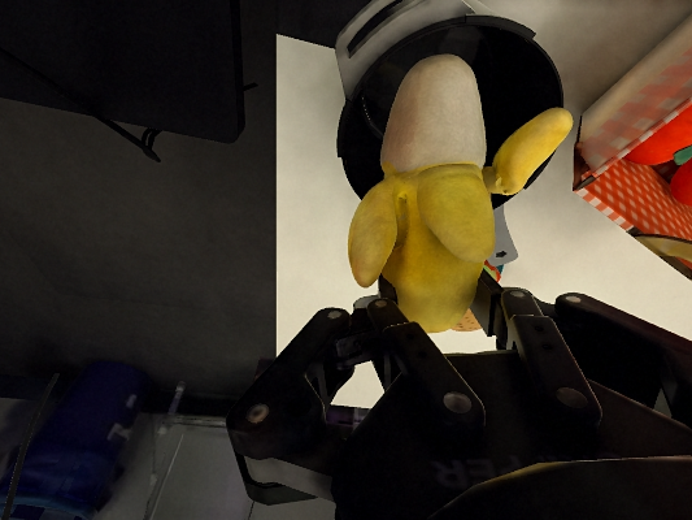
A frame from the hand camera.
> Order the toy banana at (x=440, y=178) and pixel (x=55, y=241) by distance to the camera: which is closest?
The toy banana at (x=440, y=178) is nearer the lens.
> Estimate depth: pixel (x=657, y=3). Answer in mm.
That's 182 mm.
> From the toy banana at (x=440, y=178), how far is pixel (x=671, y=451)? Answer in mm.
Roughly 100 mm.
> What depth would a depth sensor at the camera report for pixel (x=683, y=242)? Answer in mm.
The camera is 155 mm from pixel (x=683, y=242).
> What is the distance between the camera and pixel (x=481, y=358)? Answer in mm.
Somewhere near 95 mm.
